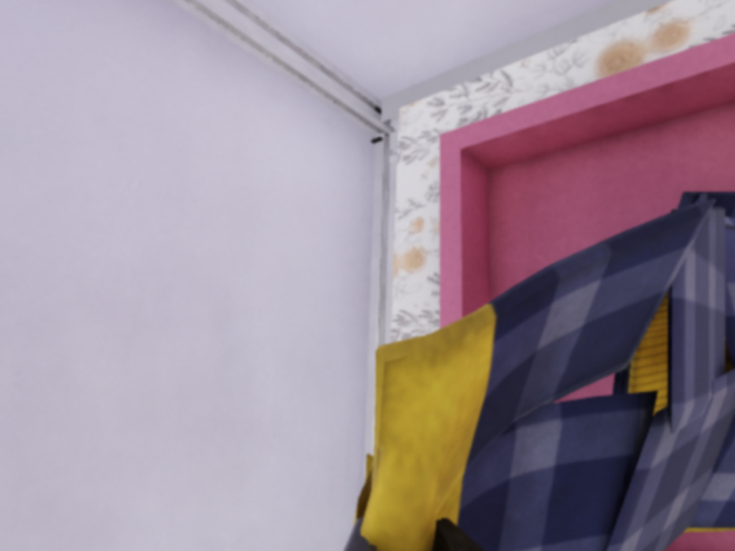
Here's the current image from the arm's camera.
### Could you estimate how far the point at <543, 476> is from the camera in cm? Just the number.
14.6

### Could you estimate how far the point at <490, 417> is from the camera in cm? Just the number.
12.1

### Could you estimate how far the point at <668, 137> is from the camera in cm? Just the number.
44.6

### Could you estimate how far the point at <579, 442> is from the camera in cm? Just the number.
14.8

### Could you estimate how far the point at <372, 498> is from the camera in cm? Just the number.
9.4

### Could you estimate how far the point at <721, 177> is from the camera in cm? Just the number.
41.6

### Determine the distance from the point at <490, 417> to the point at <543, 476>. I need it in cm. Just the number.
3.9

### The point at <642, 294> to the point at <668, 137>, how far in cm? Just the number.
37.7

